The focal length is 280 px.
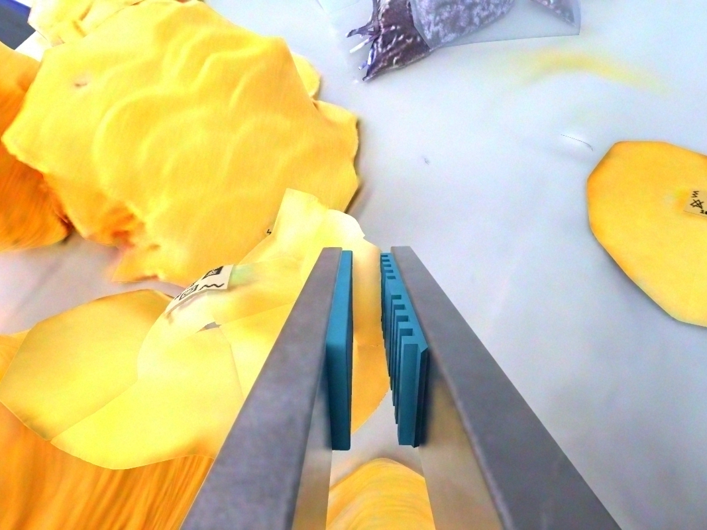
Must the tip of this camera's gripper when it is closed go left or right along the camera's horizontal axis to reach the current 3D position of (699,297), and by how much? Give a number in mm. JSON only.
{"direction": "right", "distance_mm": 283}

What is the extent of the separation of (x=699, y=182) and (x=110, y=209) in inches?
21.61

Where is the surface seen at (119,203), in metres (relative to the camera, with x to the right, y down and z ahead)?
(-0.209, -0.053, 0.243)

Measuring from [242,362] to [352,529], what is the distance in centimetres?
15.2

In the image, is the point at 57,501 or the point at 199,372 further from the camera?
the point at 57,501

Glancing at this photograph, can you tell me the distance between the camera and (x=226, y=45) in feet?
0.775

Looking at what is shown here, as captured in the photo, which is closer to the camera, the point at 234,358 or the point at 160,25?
the point at 234,358

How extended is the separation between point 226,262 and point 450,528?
0.901 ft

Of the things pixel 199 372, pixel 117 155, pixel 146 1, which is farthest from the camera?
pixel 146 1

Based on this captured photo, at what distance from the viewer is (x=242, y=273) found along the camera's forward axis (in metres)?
0.140

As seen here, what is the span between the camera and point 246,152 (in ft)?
0.773

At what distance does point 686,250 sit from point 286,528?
0.372 meters

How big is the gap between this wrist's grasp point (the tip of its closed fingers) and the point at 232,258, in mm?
218

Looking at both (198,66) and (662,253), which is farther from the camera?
(662,253)

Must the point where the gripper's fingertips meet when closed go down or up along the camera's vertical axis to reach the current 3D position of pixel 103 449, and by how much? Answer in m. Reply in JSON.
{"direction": "down", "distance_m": 0.051}

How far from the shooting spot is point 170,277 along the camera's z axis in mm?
288

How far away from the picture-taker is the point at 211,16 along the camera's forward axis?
0.883 ft

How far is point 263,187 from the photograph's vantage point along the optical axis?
9.82 inches

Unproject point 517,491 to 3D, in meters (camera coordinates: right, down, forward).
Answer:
(0.012, 0.017, 0.021)

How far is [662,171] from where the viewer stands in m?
0.274

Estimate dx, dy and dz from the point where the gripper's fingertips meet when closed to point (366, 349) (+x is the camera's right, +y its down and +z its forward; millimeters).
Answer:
(0, 22, 4)

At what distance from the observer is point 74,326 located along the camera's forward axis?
137 millimetres

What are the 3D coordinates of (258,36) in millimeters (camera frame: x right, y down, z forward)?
(-89, -209, 255)

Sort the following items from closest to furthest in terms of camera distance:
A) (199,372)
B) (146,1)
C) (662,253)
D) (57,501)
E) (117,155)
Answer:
(199,372) → (57,501) → (117,155) → (662,253) → (146,1)

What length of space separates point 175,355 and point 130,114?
21.6 cm

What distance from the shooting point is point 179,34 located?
0.243 metres

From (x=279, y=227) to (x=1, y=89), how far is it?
30.8cm
